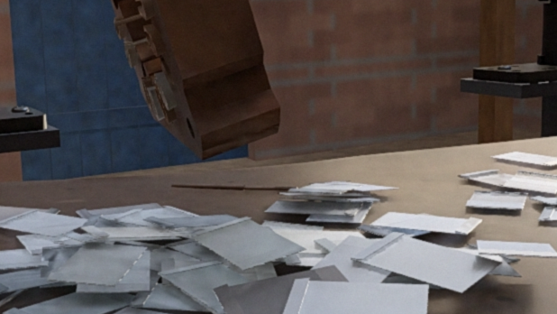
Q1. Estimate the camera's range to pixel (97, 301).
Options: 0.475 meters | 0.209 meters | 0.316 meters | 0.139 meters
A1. 0.316 meters

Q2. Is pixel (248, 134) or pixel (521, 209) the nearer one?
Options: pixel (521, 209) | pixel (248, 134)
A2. pixel (248, 134)

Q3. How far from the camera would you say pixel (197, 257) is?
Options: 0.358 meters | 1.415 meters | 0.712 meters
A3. 0.358 meters

